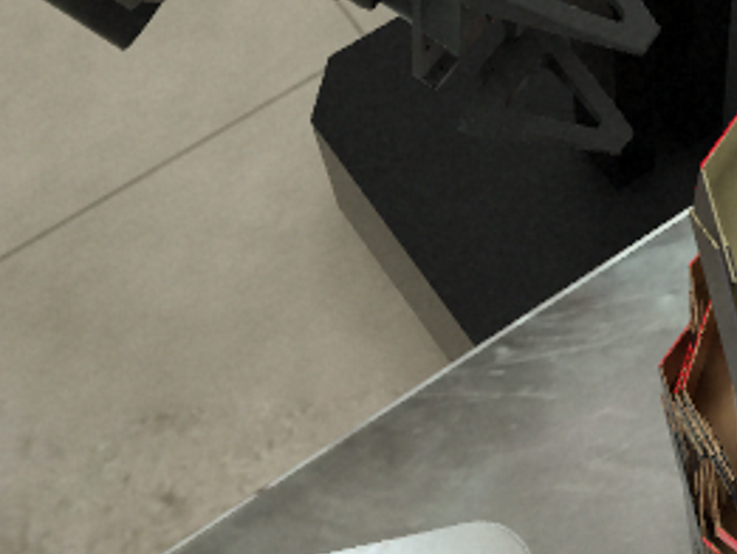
The distance between the lens and pixel x=114, y=193 is 2.3m.
The z-distance from the camera to pixel x=712, y=182 is 0.8m.
Between pixel x=122, y=467 and pixel x=518, y=549, the one that lies farther from the camera is pixel x=122, y=467.
Ranking pixel x=583, y=431 and pixel x=549, y=244 by depth, the farther comes out as pixel x=549, y=244.
